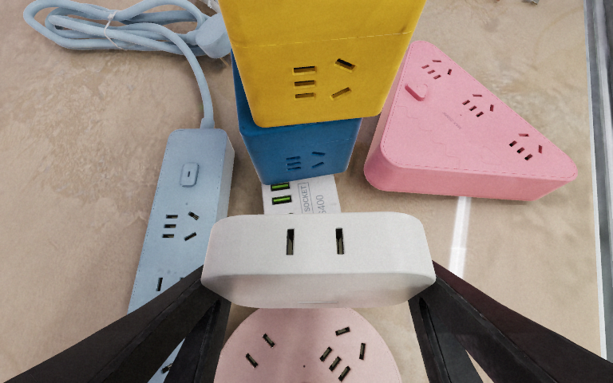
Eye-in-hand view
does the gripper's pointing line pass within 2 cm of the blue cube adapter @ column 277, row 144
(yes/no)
No
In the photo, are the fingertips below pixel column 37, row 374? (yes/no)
No.
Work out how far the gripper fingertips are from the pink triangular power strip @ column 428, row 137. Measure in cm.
About 12 cm.
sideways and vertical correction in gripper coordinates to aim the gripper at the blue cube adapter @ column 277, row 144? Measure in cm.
You'd move 2 cm left and 3 cm up.
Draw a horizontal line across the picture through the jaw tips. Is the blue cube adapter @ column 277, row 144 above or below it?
In the picture, the blue cube adapter @ column 277, row 144 is above the jaw tips.
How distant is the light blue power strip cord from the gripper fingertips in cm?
Roughly 27 cm.
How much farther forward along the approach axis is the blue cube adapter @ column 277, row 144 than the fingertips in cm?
Still 5 cm.
